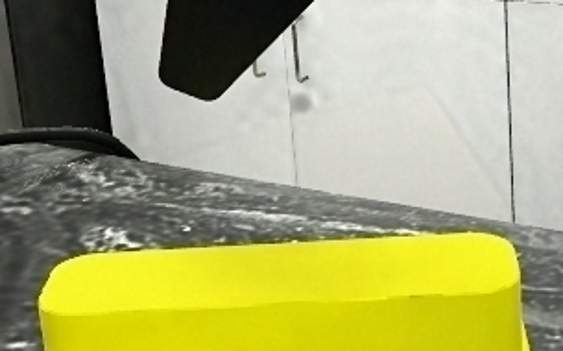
Depth comparison of the surface at (x=261, y=189) and the surface at (x=189, y=346): the farther is the surface at (x=261, y=189).
Depth comparison of the surface at (x=207, y=327) and the surface at (x=179, y=202): the farther is the surface at (x=179, y=202).
Depth comparison of the surface at (x=161, y=314) and the surface at (x=425, y=217): the farther is the surface at (x=425, y=217).
